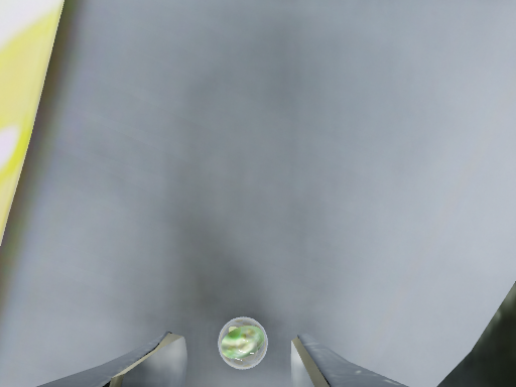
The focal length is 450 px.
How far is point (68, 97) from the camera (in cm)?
11.9
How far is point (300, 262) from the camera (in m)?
0.131
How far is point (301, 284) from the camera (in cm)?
13.3
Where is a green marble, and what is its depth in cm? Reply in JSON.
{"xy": [250, 337], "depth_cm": 12.4}
